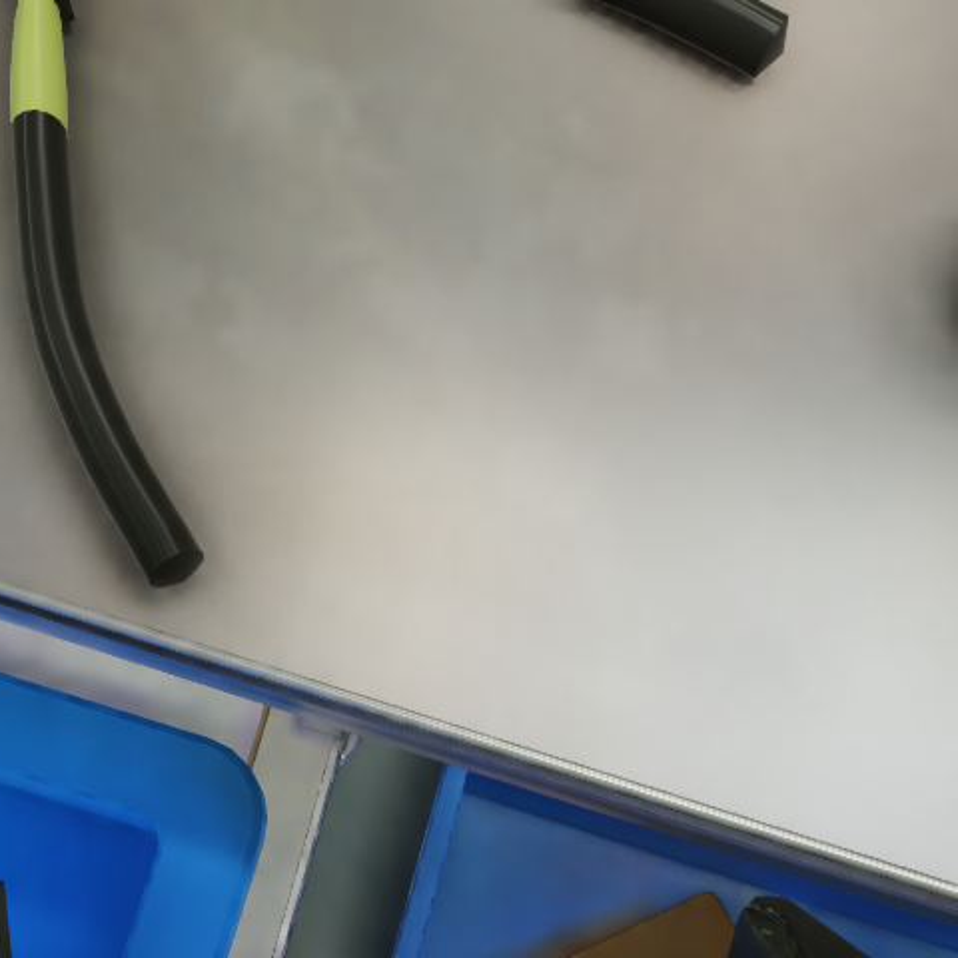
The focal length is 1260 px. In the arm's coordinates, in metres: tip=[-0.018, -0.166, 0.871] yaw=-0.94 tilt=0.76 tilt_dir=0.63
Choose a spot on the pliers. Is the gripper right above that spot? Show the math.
Pliers: at (46, 180)
Where the gripper would land: (357, 922)
Error right in the image ≈ -0.049 m
Error up in the image ≈ 0.105 m
Image right, in the arm's axes = (cos(yaw), sin(yaw)) = (cos(-0.94), sin(-0.94)) = (0.590, -0.808)
Image up, in the arm's axes = (-sin(yaw), cos(yaw)) = (0.808, 0.590)
Move = error right * image right + error up * image up = -0.049 * (0.590, -0.808) + 0.105 * (0.808, 0.590) = (0.056, 0.102) m
New position = tip + move = (-0.018, -0.166) + (0.056, 0.102) = (0.038, -0.064) m
Length of the move = sqrt(0.056^2 + 0.102^2) = 0.116 m
Lined up (within 0.02 m)? 0.116 >= 0.02, so no
